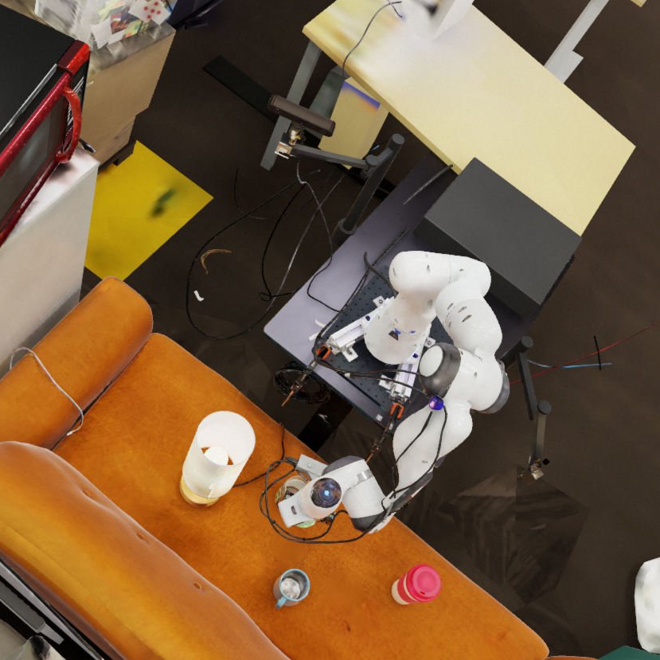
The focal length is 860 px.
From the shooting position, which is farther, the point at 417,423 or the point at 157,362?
the point at 157,362

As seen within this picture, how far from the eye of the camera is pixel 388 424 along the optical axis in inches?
88.91

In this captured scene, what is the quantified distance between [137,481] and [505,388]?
41.79 inches

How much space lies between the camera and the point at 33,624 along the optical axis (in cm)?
168.9

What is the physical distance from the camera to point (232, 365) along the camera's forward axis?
121.97 inches

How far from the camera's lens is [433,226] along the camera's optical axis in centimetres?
260.5

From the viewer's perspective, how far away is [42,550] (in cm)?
176.7

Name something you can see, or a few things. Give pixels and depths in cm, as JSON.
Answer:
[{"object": "blue mug", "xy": [295, 581], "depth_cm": 231.7}]

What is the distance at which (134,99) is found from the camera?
2.85 meters

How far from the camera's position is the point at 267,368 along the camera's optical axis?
10.298 feet

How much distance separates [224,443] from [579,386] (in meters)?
1.86

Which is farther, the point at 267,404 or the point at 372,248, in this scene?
the point at 267,404

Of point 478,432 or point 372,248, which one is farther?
point 478,432

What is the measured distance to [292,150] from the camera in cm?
215.2

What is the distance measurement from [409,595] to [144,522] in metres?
0.73

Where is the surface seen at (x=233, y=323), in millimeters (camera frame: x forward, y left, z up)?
(3185, 359, 24)

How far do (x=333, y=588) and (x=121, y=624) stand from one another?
748 millimetres

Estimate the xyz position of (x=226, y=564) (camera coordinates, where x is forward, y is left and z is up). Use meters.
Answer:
(2.300, 0.278, -0.629)
